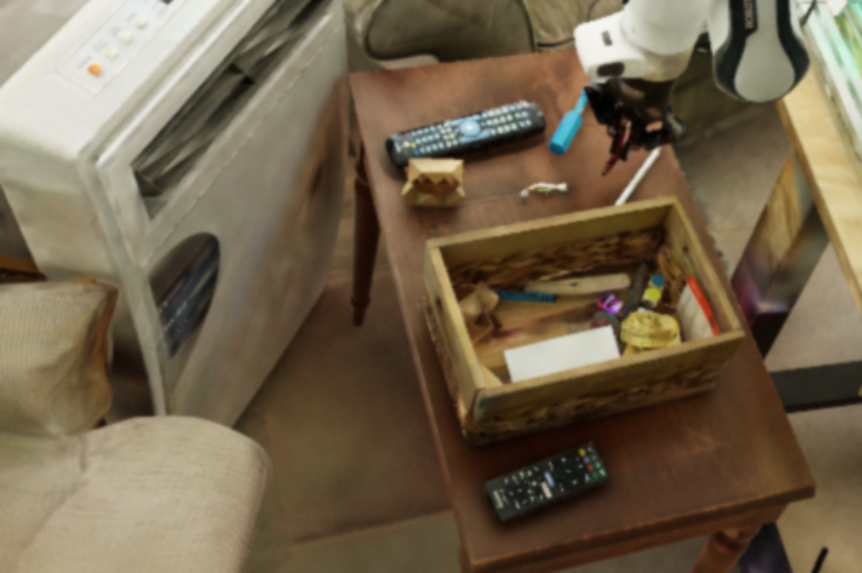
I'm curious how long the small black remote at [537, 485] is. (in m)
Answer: 0.13m.
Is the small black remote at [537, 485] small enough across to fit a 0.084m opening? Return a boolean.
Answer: True
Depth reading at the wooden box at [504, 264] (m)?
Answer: 1.47m.
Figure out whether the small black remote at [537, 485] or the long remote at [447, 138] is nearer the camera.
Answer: The small black remote.
